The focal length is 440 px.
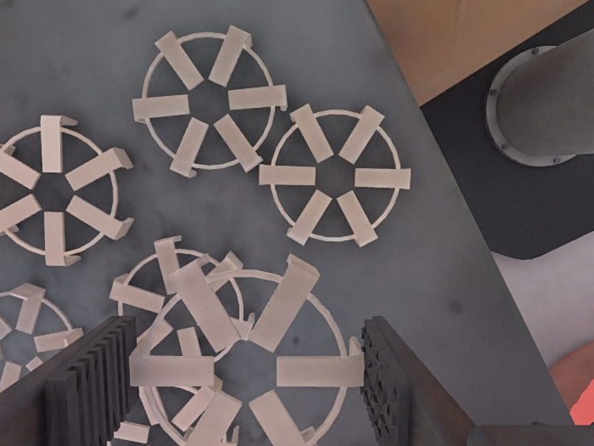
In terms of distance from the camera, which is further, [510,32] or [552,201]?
[552,201]

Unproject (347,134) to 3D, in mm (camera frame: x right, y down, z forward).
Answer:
(22, -39, 195)

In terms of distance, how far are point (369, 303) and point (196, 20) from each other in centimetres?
14.7

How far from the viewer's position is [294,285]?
0.366 ft

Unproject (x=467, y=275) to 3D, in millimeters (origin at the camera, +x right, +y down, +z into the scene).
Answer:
(78, 24, 203)

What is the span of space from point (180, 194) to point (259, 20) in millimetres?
83

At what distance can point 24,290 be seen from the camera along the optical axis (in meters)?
0.192

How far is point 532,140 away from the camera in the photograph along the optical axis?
736 mm

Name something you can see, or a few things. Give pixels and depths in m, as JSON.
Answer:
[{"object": "cream star insert", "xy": [302, 273], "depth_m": 0.112}]

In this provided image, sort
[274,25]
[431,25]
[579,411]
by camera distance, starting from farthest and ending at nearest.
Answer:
1. [579,411]
2. [431,25]
3. [274,25]

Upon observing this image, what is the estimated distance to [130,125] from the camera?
0.193 metres

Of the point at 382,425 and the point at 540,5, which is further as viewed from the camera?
the point at 540,5

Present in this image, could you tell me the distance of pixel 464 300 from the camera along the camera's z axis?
20.4 centimetres

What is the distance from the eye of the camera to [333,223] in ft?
0.654

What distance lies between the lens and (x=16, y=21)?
188 mm

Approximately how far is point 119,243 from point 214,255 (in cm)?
4.4

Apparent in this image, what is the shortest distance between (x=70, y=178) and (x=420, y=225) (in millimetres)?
153

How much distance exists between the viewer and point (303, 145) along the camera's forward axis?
19.5cm
